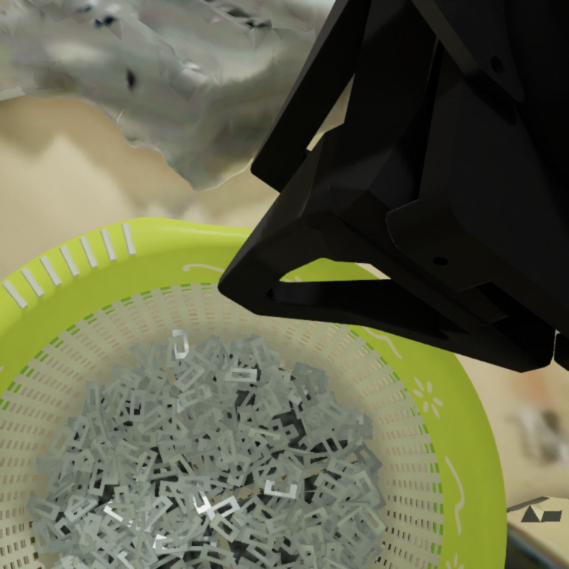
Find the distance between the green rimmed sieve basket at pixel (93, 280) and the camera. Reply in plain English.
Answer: Estimated at 26.5 cm.
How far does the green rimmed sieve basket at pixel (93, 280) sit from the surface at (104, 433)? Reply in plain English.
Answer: 7.0 cm
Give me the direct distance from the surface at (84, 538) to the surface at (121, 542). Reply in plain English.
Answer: 1.2 cm
